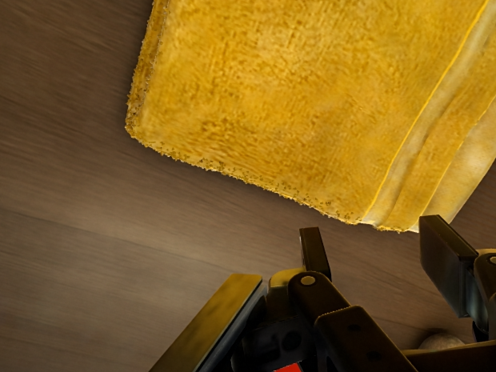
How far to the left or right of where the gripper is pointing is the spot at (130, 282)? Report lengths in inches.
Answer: Probably 5.0 inches to the left.
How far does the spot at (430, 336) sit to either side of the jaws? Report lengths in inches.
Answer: Something like 2.8 inches to the right.
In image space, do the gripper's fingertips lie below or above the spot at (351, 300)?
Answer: The gripper's fingertips appear above the spot at (351, 300) in the shot.
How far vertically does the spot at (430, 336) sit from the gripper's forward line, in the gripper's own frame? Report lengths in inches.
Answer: 4.6 inches down in the tool frame.
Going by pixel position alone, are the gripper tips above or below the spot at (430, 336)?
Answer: The gripper tips appear above the spot at (430, 336) in the image.
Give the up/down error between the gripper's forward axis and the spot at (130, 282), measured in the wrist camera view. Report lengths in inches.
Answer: Estimate: 2.6 inches down.
